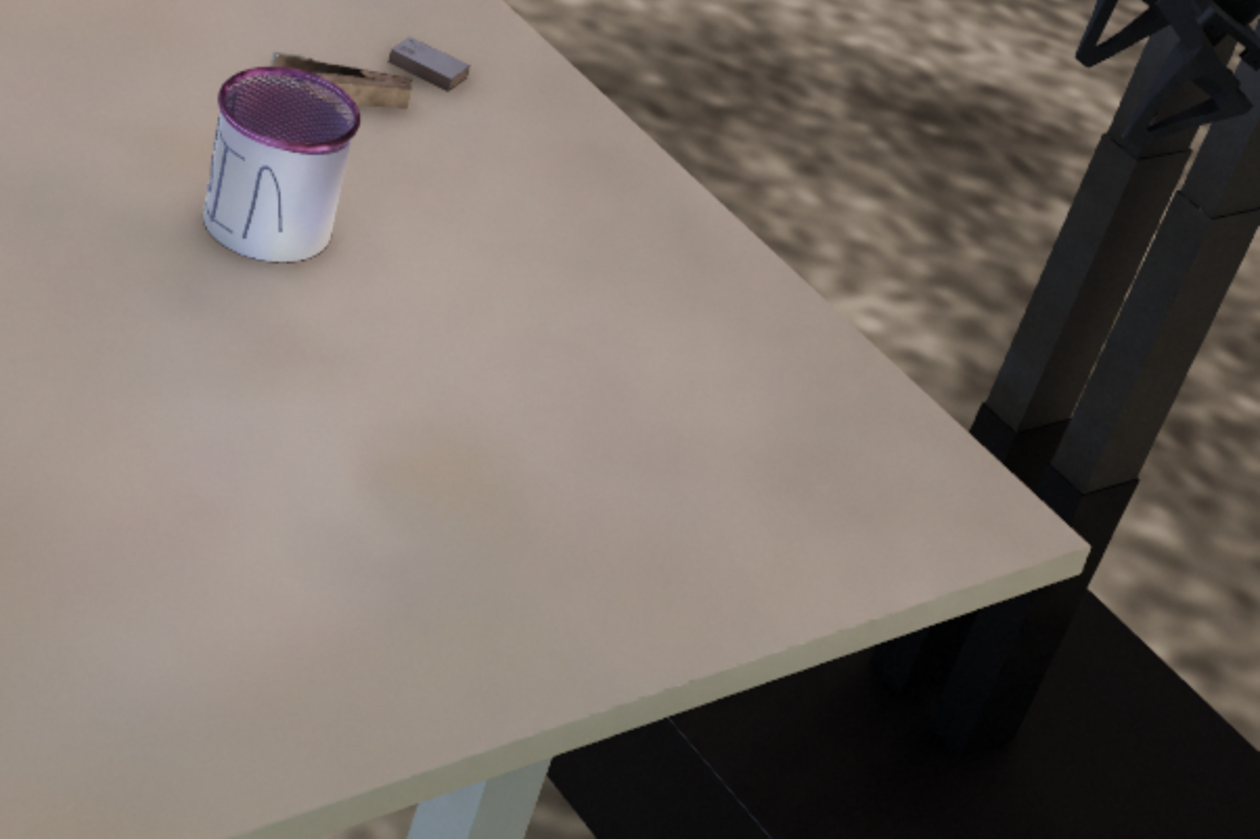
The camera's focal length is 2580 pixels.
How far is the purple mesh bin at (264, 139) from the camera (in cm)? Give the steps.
Actual size ≈ 12.5 cm
Edge pixels: (269, 261), (293, 69)
Size in the image = √((293 − 269)² + (261 − 69)²) = 193 px
Depth = focal length × actual size ÷ size in the image = 2580 × 12.5 ÷ 193 = 167.1 cm
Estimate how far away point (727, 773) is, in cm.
251.3
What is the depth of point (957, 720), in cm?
260.2
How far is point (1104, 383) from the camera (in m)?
2.382
